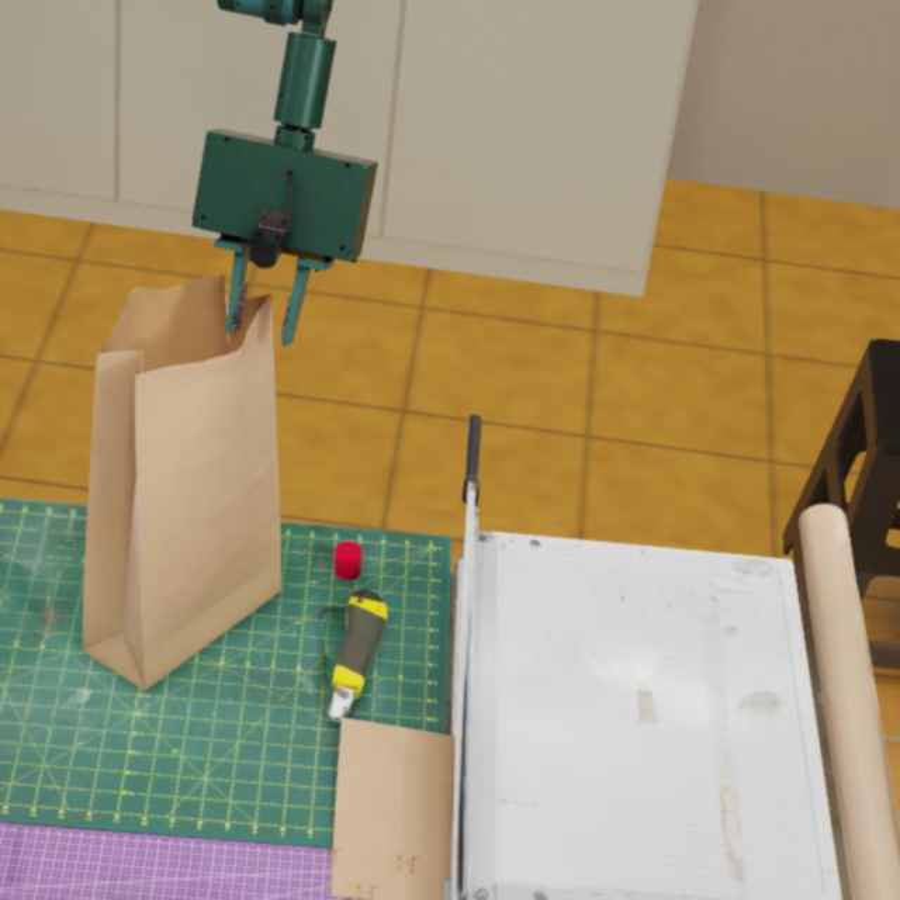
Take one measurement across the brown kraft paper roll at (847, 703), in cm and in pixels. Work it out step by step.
Physical size ≈ 5.3 cm
Edges: (824, 707), (877, 698)
Size in the image = √((877 - 824)² + (707 - 698)²) = 54 px
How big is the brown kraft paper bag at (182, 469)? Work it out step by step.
Physical size ≈ 37.8 cm
Edges: (182, 284), (182, 663)
Size in the image = 663 - 284 = 379 px
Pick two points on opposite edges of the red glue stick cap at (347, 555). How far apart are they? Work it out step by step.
Physical size ≈ 3.9 cm
Edges: (346, 579), (349, 541)
Size in the image = √((349 - 346)² + (579 - 541)²) = 38 px
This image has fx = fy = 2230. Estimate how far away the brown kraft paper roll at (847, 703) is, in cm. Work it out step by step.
Depth = focal length · physical size / size in the image = 2230 · 5.3 / 54 = 218.9 cm
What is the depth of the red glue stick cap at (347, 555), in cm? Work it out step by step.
Depth = focal length · physical size / size in the image = 2230 · 3.9 / 38 = 228.9 cm
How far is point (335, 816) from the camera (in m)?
2.051
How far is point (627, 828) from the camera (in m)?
2.030
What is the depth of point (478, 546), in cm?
231.6
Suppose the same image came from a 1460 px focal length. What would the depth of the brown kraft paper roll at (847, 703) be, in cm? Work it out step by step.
Depth = focal length · physical size / size in the image = 1460 · 5.3 / 54 = 143.3 cm
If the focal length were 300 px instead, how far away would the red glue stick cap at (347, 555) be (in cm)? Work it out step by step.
Depth = focal length · physical size / size in the image = 300 · 3.9 / 38 = 30.8 cm
